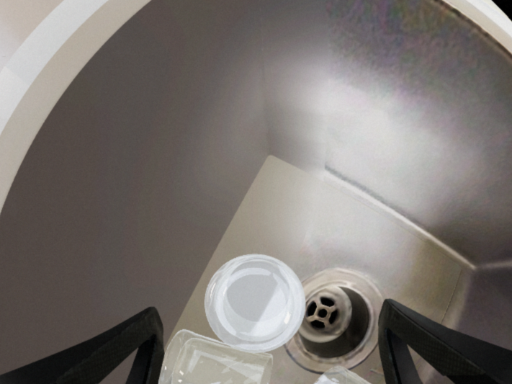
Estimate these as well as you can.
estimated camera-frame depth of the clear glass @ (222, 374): 176mm
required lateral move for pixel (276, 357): right
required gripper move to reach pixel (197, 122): left by 36mm, up by 75mm, forward by 57mm
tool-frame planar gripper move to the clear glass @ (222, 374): left by 33mm, down by 104mm
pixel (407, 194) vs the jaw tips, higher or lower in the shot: higher
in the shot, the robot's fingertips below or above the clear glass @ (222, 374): above
